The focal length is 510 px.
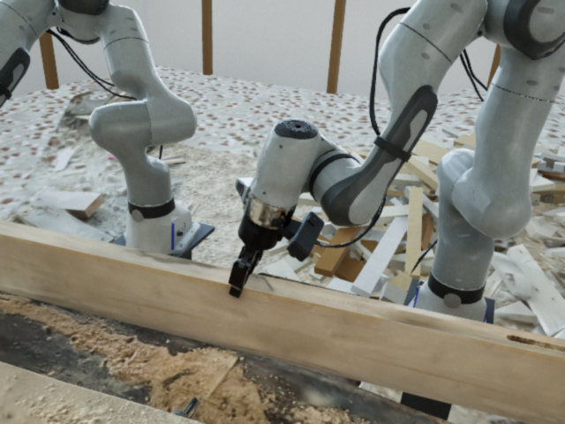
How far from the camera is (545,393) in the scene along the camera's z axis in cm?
87.3

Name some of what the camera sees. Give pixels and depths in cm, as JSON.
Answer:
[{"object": "long white slab", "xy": [518, 283], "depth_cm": 195.8}, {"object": "light wooden structure", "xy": [33, 270], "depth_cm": 110.4}, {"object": "white angular slab", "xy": [516, 313], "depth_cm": 180.9}]

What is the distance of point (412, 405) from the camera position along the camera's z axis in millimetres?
1241

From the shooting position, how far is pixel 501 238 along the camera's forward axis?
899 millimetres

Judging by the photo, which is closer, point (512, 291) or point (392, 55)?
point (392, 55)

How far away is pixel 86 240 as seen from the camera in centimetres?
108.0

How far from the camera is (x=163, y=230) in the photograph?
1.308 meters

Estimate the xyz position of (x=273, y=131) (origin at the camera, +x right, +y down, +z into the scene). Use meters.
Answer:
(-0.015, -0.128, 0.811)

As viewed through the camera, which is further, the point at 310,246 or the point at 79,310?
the point at 79,310

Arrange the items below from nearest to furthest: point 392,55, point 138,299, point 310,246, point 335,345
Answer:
point 392,55 → point 310,246 → point 335,345 → point 138,299

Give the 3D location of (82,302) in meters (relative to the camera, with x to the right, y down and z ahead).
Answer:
(-0.432, 0.195, 1.103)

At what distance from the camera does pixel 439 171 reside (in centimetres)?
104.9

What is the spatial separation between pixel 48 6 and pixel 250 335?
2.932 feet

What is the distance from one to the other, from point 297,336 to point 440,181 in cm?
42.0

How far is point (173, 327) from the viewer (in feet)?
3.469

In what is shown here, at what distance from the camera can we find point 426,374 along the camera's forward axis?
926 mm

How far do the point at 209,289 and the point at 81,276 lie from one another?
0.292 m

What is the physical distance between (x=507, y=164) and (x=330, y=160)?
312 mm
